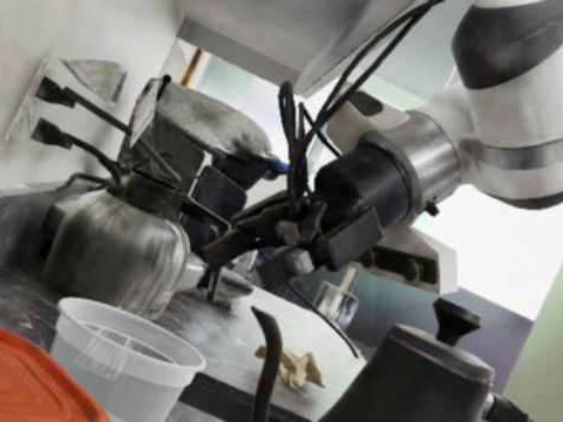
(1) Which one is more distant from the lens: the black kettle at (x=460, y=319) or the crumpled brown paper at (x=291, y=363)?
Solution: crumpled brown paper
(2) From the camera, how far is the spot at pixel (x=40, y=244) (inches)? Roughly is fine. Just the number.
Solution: 47
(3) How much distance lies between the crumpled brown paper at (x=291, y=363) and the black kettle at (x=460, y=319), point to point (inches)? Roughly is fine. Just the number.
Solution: 20
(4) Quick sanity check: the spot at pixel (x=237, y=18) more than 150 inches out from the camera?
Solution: no
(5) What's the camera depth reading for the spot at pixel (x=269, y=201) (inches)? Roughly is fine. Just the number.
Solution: 30
